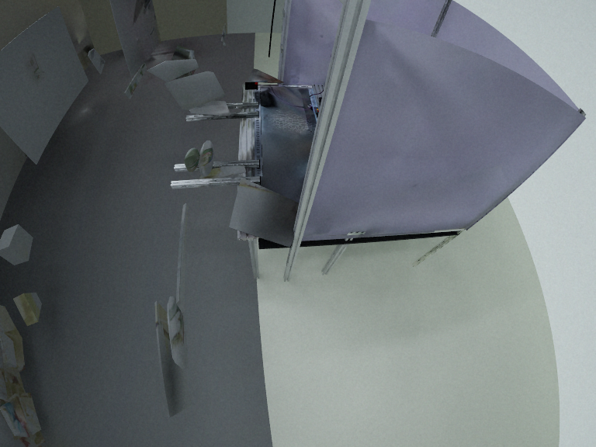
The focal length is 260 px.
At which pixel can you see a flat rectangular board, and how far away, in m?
[267, 222], 1.201 m

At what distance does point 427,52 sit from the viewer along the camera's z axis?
0.444 m

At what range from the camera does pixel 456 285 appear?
1985 mm

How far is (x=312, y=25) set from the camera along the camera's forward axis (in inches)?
53.82

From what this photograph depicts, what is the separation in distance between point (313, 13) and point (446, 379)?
2.787 m

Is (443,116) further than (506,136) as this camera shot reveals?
No

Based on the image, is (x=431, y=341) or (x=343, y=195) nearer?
(x=343, y=195)

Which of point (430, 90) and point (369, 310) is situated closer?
point (430, 90)

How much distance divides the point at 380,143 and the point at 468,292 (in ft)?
6.523

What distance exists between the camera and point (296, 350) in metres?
1.640

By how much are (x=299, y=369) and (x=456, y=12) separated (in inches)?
103.01

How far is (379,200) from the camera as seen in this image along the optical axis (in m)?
1.003

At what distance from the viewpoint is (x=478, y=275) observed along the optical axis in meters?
2.053

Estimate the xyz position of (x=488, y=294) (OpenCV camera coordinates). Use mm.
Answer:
(1797, 670, 1972)

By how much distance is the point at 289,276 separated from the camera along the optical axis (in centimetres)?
175.6

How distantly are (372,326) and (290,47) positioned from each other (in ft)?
6.700

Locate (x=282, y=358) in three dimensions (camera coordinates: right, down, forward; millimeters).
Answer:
(-106, 900, 1604)

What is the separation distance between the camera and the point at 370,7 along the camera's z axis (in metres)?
1.248
